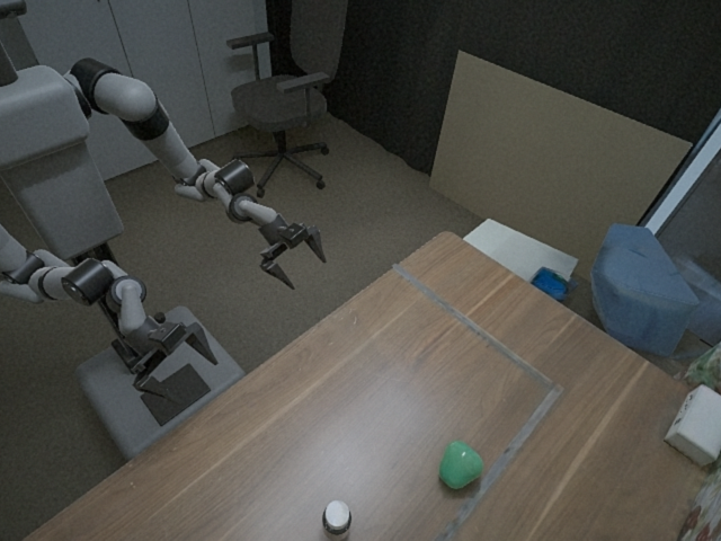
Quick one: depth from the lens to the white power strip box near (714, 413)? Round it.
0.9 m.
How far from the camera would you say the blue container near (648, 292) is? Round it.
1.7 m.
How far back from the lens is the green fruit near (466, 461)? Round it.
0.8 m.
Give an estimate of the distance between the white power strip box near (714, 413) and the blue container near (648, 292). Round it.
1.0 m.
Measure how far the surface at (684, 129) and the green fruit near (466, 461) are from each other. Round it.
1.7 m.
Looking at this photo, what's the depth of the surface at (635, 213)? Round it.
2.0 m.
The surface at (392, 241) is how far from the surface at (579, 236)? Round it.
0.9 m.
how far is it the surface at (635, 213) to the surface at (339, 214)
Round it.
1.4 m.
